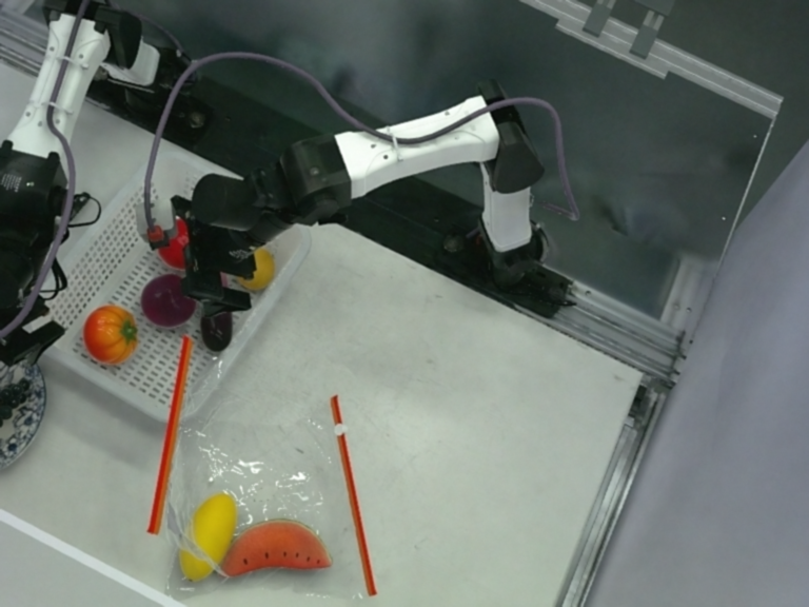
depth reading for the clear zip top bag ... 1.41 m
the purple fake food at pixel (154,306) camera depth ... 1.57 m
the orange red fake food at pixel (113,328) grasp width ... 0.07 m
